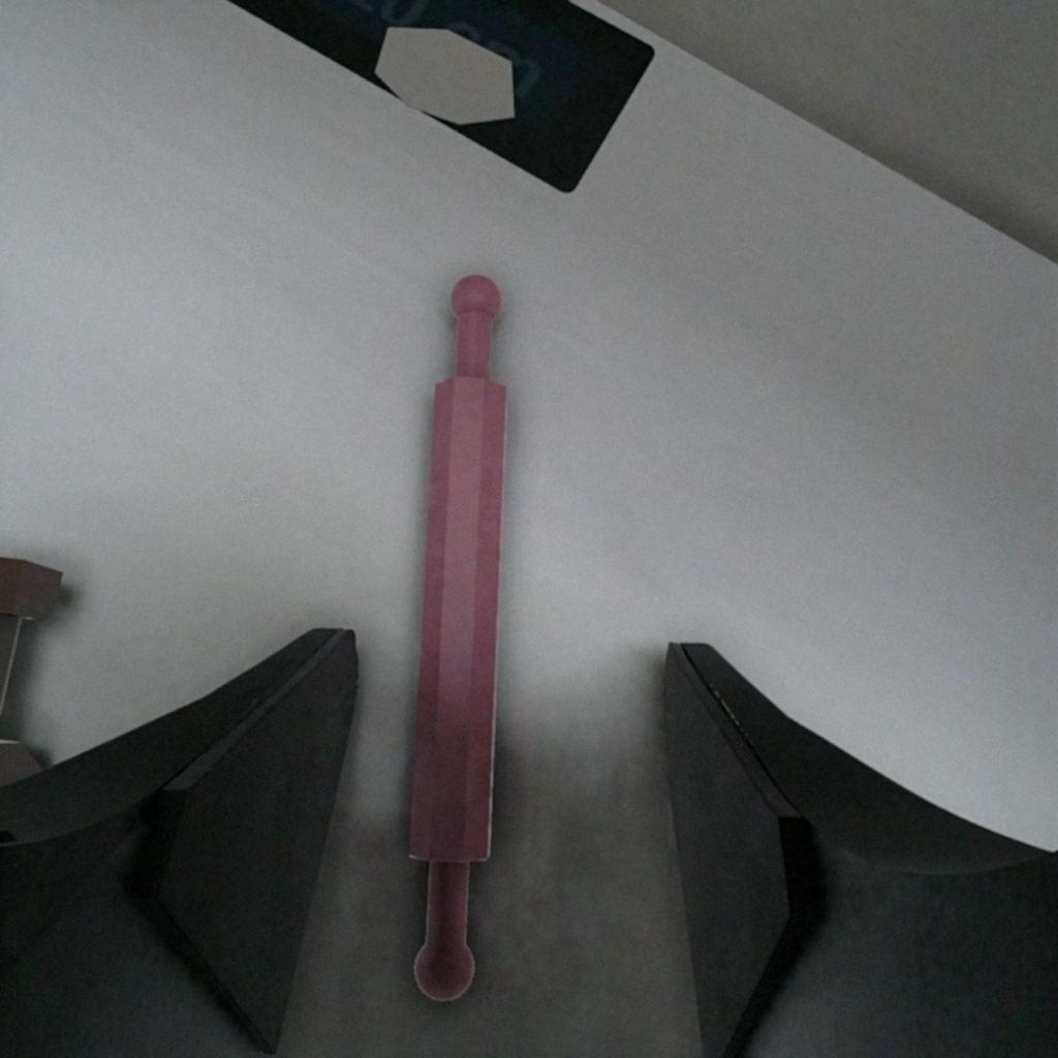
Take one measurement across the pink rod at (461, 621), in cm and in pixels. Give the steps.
Physical size ≈ 11.4 cm
Endpoints: (441, 1000), (481, 274)
Size in pixels = sqrt((481 - 441)^2 + (1000 - 274)^2) = 727 px
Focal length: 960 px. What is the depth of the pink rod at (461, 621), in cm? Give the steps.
Depth = focal length * physical size / size in pixels = 960 * 11.4 / 727 = 15.1 cm
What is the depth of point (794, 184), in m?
0.178
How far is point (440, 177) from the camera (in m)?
0.179
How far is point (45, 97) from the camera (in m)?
0.184
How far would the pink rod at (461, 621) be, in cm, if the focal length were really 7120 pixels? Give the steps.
Depth = focal length * physical size / size in pixels = 7120 * 11.4 / 727 = 111.6 cm
